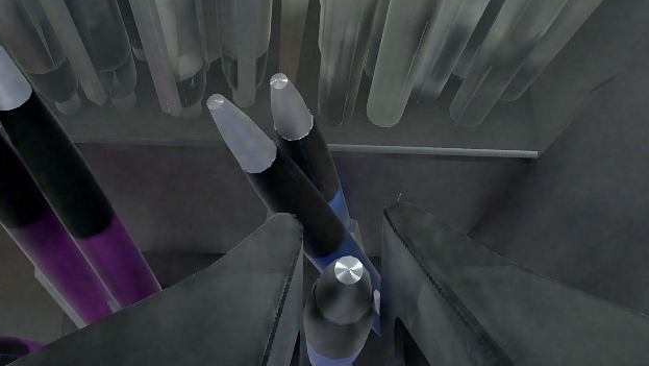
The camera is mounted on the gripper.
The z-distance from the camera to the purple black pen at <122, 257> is 18cm.
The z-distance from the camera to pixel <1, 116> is 14cm.
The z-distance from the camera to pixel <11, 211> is 16cm.
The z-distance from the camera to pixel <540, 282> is 7cm.
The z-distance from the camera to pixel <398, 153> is 19cm.
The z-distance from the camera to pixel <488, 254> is 8cm.
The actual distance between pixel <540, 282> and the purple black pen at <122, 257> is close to 13cm.
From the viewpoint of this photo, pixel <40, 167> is 15cm away.
